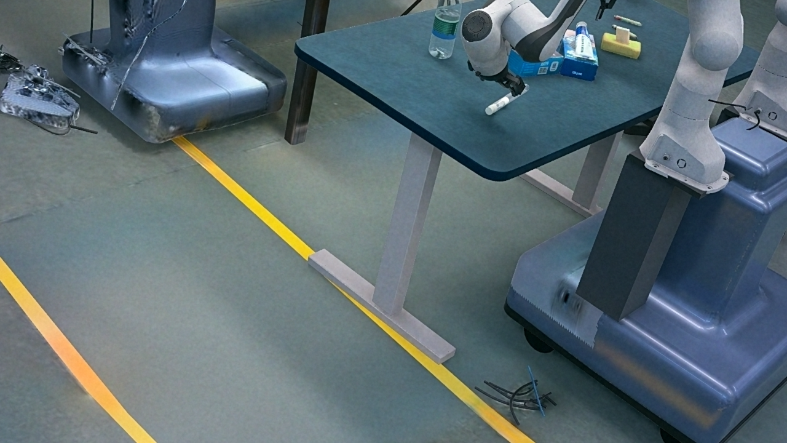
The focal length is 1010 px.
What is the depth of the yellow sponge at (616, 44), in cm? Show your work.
Actual size ≈ 11.6 cm
Opposite edges: (601, 40), (640, 51)
Apparent size = √((640 - 601)² + (51 - 40)²) = 41 px
Depth = focal length × actual size / apparent size = 1010 × 11.6 / 41 = 285.8 cm
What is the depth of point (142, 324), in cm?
273.7
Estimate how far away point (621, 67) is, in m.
2.911
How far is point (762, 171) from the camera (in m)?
2.505
